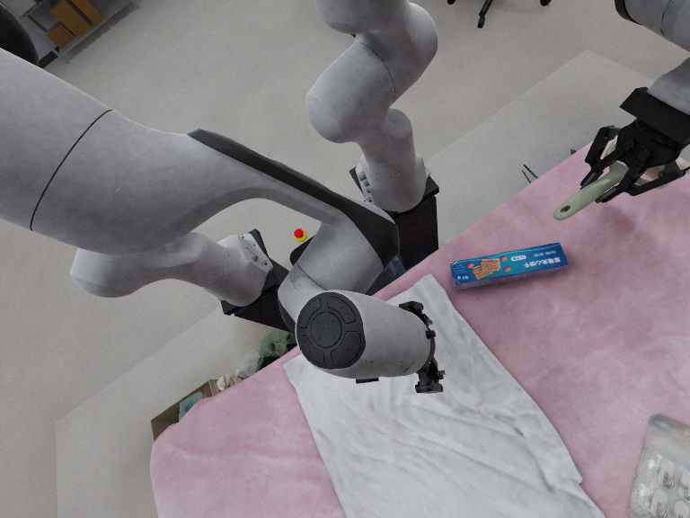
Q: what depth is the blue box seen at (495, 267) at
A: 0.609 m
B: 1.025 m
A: A: 0.609 m
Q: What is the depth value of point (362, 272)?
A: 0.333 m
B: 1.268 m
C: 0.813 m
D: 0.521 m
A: A: 0.333 m
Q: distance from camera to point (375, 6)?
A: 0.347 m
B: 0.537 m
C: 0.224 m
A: A: 0.347 m
